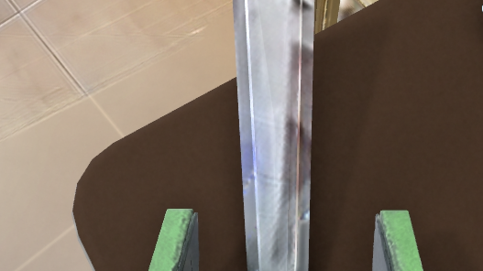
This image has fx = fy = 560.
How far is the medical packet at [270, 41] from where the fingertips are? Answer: 2.2 inches
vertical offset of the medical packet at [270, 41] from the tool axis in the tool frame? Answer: up 1.9 inches
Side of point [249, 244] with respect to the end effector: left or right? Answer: left
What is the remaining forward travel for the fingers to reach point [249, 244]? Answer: 0.2 inches
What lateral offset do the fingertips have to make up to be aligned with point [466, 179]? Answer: right 2.4 inches
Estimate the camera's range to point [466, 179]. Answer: 7.4 inches
